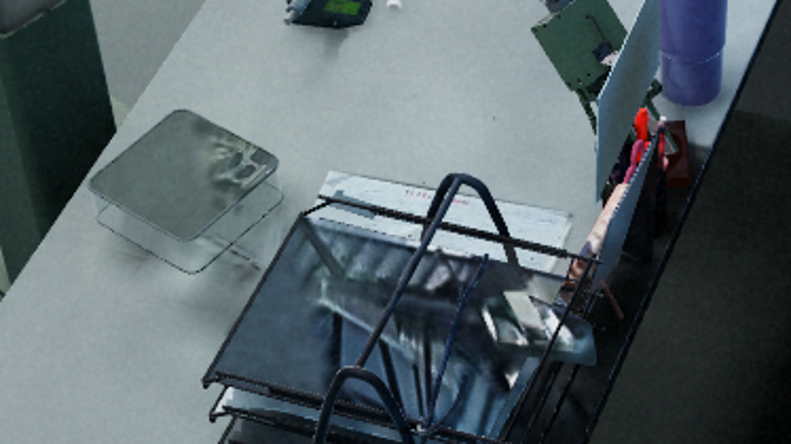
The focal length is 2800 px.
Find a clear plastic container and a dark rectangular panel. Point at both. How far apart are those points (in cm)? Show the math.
Clear plastic container: at (182, 208), depth ≈ 333.3 cm
Dark rectangular panel: at (639, 216), depth ≈ 331.0 cm
Gap across the image ≈ 54.3 cm
Depth gap = 333.3 - 331.0 = 2.3 cm
Distance = √(gap across the image² + depth gap²) = √(54.3² + 2.3²) = 54.3 cm
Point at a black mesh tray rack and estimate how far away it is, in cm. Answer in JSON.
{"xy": [377, 339], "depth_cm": 291.6}
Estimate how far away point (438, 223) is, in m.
3.034
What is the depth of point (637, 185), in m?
3.214
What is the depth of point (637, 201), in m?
3.296
